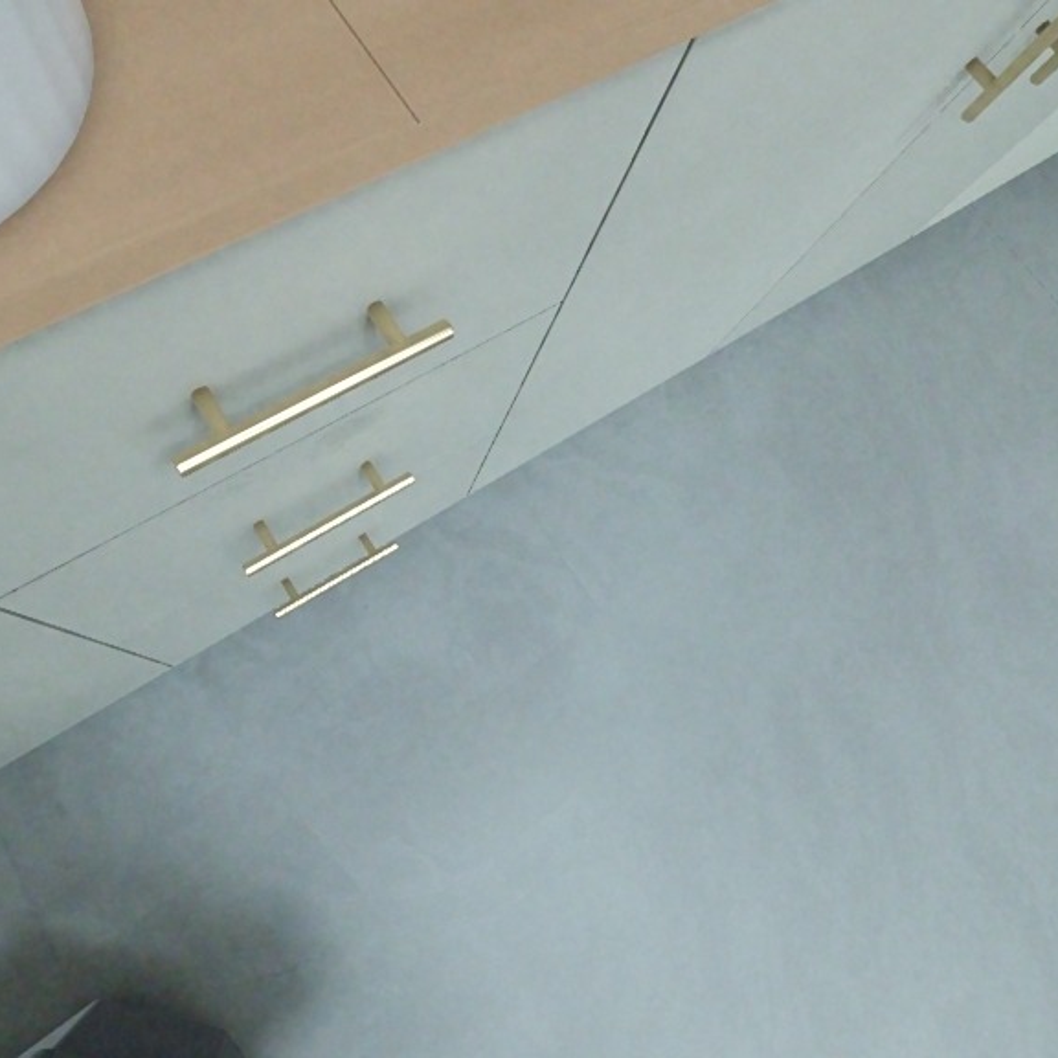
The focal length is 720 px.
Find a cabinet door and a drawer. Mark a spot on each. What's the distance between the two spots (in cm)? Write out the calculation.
Cabinet door: at (709, 217), depth ~ 51.4 cm
Drawer: at (182, 562), depth ~ 52.7 cm
Difference across the image ~ 45.6 cm
Depth difference = 52.7 - 51.4 = 1.3 cm
Distance = sqrt(difference across the image**2 + depth difference**2) = sqrt(45.6**2 + 1.3**2) = 45.6 cm
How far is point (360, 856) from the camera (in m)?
0.890
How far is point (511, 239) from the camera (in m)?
0.374
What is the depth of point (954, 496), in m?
1.109
